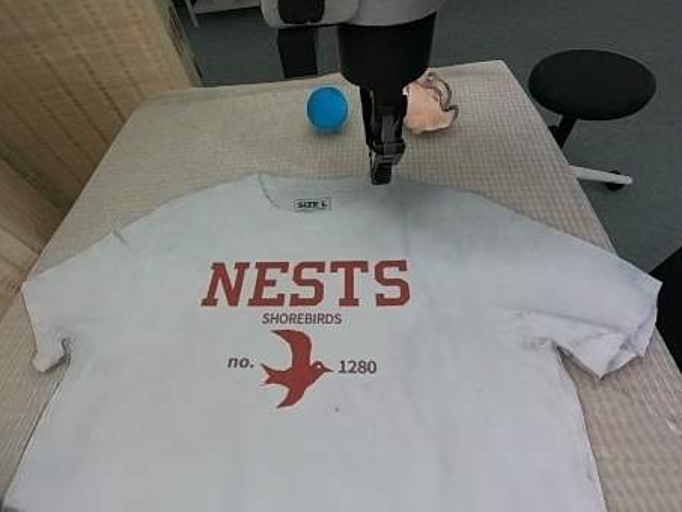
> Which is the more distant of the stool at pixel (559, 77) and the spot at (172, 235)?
The stool at pixel (559, 77)
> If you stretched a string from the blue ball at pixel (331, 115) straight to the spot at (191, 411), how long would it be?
Around 424 millimeters
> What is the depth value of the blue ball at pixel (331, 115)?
Around 513 millimeters
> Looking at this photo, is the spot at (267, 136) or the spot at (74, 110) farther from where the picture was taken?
The spot at (74, 110)
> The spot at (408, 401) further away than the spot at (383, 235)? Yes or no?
No
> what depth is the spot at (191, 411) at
Around 319 millimeters
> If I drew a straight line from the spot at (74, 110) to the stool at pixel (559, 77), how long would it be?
Around 1309 millimeters
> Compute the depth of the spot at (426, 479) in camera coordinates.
Around 277 millimeters
